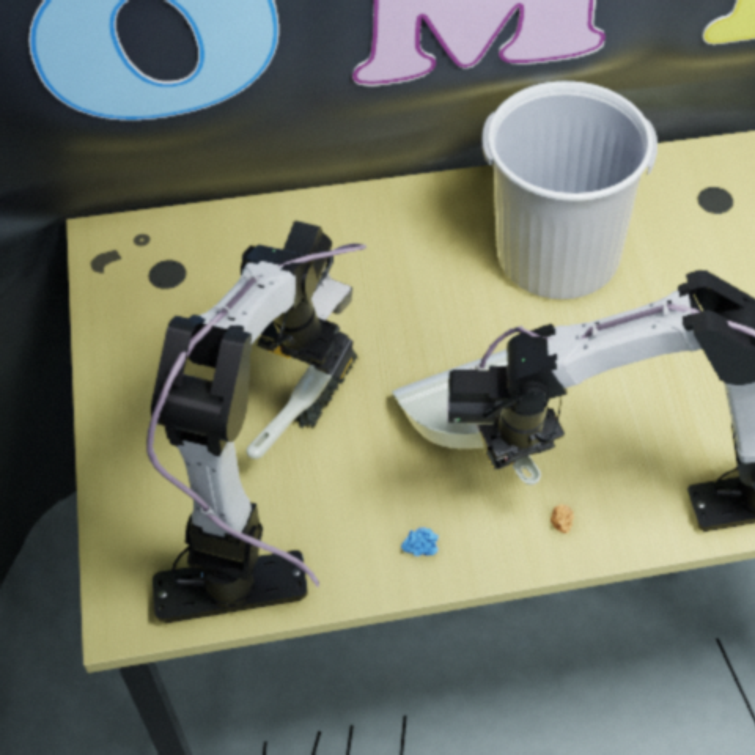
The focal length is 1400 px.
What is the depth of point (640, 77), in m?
2.226
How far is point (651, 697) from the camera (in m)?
2.592
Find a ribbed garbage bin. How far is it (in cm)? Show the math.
Position in the image: (604, 142)
Edge pixels: (569, 81), (569, 298)
Size in pixels = 298 - 81 = 217 px
Real size: about 32.8 cm
Distance from the camera = focal length * real size / size in pixels = 1400 * 32.8 / 217 = 211.6 cm
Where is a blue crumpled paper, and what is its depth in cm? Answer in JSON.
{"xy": [417, 545], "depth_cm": 189.9}
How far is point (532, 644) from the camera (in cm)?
264.8
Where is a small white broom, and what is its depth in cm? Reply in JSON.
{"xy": [312, 397], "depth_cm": 199.8}
